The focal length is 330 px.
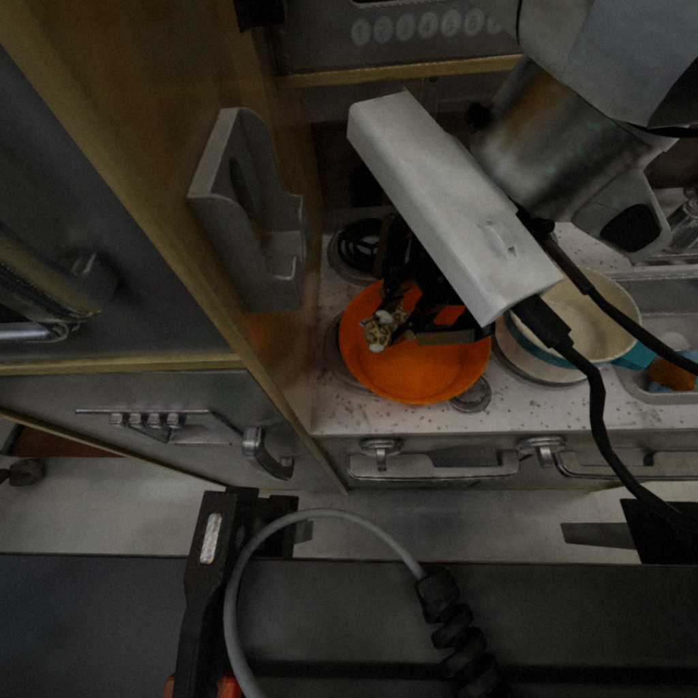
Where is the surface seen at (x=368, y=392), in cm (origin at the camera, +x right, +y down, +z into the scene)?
(2.2, 5.0, 37.7)

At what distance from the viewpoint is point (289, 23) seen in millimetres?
239

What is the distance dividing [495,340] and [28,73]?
0.408m

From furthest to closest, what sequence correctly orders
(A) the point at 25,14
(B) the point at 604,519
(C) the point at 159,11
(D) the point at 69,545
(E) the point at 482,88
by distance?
(D) the point at 69,545 > (B) the point at 604,519 > (E) the point at 482,88 > (C) the point at 159,11 > (A) the point at 25,14

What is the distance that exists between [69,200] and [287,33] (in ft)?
0.756

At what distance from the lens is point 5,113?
91mm

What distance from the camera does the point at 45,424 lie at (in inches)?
13.37

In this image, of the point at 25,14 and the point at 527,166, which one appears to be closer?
the point at 25,14

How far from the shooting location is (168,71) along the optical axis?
0.118 meters

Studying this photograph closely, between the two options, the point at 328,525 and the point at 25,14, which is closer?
the point at 25,14

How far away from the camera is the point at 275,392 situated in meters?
0.253

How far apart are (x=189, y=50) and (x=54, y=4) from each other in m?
0.074

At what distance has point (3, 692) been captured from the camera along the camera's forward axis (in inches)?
5.80

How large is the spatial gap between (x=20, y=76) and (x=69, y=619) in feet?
0.725

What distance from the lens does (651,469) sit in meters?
0.440

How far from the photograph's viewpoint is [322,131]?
44.9 cm

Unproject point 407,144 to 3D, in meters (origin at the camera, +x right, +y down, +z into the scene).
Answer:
(0.029, -0.101, 0.162)
